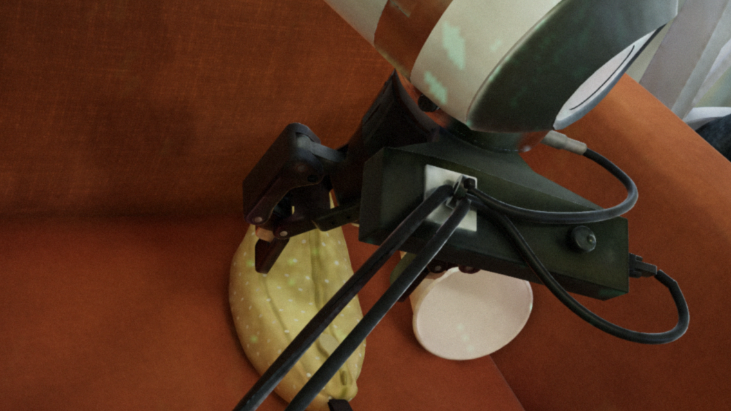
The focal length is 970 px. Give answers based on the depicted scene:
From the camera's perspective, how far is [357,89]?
684 millimetres

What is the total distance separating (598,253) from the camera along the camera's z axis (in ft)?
1.495

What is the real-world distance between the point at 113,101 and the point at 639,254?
1.156ft

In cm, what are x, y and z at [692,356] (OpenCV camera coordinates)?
(20.5, 9.4, 61.3)

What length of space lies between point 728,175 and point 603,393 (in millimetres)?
169

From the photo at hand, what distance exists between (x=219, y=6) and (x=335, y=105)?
0.124 m

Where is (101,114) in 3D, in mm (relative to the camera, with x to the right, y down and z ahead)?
(-160, -55, 589)

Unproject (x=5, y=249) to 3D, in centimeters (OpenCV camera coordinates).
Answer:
(-22.2, 2.7, 59.8)

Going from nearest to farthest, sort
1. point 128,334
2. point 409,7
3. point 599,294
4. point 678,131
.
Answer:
point 409,7, point 599,294, point 128,334, point 678,131

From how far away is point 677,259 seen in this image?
624 millimetres

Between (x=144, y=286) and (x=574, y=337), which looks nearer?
(x=144, y=286)

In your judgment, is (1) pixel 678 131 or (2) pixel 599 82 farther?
(1) pixel 678 131

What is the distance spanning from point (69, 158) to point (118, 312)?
100 mm

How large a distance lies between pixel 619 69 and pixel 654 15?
0.123ft

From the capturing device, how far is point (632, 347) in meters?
0.649

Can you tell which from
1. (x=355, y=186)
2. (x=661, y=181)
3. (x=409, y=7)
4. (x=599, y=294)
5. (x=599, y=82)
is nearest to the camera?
(x=409, y=7)

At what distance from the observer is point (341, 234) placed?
66.8 cm

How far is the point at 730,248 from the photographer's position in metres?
0.599

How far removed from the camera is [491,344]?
0.714 meters

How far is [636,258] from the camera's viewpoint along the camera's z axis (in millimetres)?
477

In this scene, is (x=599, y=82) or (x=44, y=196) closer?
(x=599, y=82)

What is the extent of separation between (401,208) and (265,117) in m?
0.263

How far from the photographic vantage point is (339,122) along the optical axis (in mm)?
695
